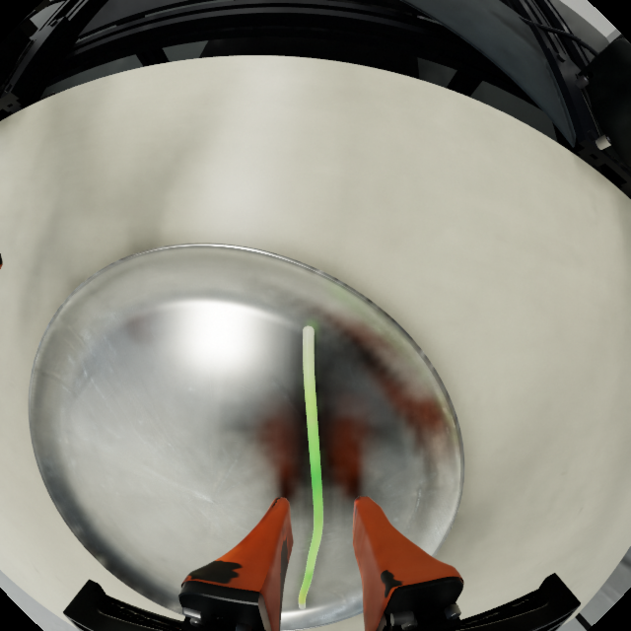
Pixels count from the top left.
distance from the point at (453, 377) to the long thin green stalk at (308, 337) is roughly 7.6 centimeters
The long thin green stalk at (308, 337) appears at a camera distance of 12.0 centimeters.
From the viewpoint of this photo, the point at (69, 125) is 12.0 centimeters away.
From where the picture was taken, the point at (412, 505) is about 12.9 centimeters away.
A string stretched from the point at (412, 505) to the point at (41, 416) would measure 23.1 centimeters.
The distance from the camera to the point at (453, 377) comes out to 13.0 centimeters.
Looking through the camera, the point at (289, 396) is about 12.6 centimeters away.
